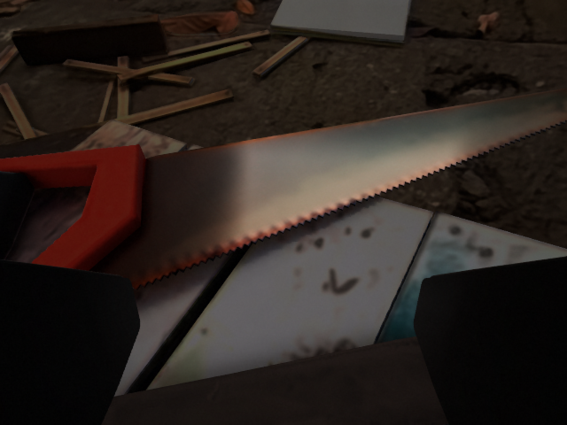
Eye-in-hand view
Looking through the camera, the dark brown block near column 36, row 53 is about 91.7 cm away.
Along the optical axis, the wooden slat near column 106, row 68 is offset behind the hand saw near column 244, row 193 by 61.9 cm.
From the lens, the surface at column 467, row 211 is about 66.7 cm away.
Measured from the camera, the surface at column 126, row 6 is 108.2 cm away.
From the look of it, the surface at column 198, row 34 is 97.5 cm from the camera.
The camera is separated from the scattered sticks near column 258, row 35 by 93.6 cm.
Along the camera's viewing axis, the surface at column 343, row 241 is 23.6 cm out.
